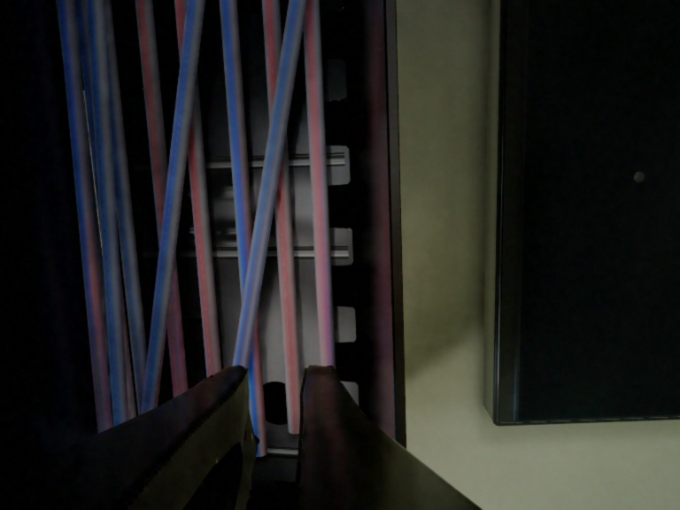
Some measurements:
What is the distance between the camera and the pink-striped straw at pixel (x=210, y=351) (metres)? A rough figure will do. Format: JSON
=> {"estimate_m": 0.23}
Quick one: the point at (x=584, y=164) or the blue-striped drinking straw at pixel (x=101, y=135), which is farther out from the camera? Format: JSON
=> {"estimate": "point at (x=584, y=164)"}
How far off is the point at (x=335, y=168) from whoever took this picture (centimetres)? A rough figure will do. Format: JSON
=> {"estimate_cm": 22}
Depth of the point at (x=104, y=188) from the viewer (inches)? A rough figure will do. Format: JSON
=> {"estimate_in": 9}
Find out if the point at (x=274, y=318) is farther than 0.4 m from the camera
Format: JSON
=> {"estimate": false}
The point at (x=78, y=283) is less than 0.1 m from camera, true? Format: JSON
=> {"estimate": false}
